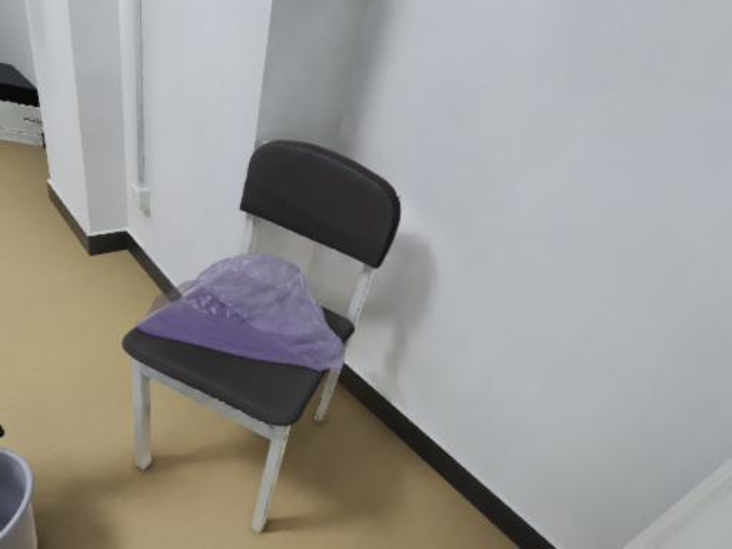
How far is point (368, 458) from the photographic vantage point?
121.9cm

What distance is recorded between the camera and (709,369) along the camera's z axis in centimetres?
74.7

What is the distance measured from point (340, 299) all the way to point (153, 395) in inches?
24.74

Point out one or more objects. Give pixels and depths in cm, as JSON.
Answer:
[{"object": "purple plastic bag", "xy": [263, 285], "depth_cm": 88.3}]

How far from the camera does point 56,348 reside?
4.108ft

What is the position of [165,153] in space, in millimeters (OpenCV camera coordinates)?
(-656, -394, 1325)

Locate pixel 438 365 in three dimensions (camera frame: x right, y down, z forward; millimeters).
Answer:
(205, 257, 1151)

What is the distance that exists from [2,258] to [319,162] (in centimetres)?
139.3

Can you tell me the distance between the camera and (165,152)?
1.323 m

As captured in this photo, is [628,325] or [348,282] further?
[348,282]

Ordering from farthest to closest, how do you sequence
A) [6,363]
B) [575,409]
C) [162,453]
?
[6,363], [162,453], [575,409]

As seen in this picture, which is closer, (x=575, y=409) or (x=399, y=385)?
(x=575, y=409)

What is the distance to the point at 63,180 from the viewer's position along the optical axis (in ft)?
5.642

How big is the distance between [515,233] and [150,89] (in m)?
1.194

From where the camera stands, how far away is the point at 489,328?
1.017m

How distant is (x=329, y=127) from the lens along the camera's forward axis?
1132mm

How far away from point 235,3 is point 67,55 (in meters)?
0.794

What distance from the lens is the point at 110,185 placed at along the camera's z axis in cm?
157.8
